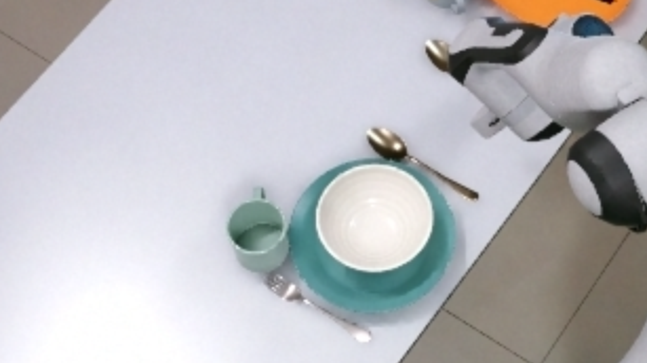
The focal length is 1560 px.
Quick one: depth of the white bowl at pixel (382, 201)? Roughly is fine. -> 2.3 m from the camera.
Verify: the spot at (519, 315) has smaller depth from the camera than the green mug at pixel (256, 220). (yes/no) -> No.
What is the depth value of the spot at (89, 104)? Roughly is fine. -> I'd estimate 2.5 m.
